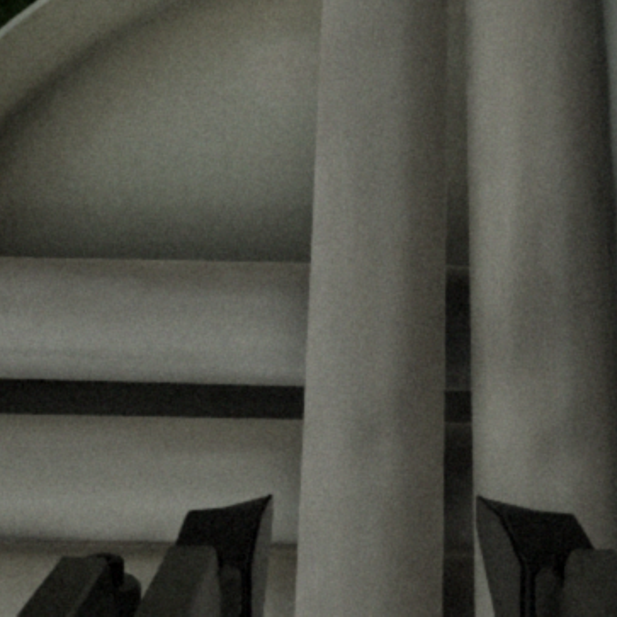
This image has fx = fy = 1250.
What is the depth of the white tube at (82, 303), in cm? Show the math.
Real size ≈ 2.9 cm
Edge pixels: (81, 380), (84, 258)
Size in the image = √((84 − 81)² + (380 − 258)²) = 122 px
Distance = focal length × real size ÷ size in the image = 1250 × 2.9 ÷ 122 = 29.7 cm
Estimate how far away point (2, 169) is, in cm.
33.7
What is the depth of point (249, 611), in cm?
17.5
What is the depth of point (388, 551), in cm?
24.2
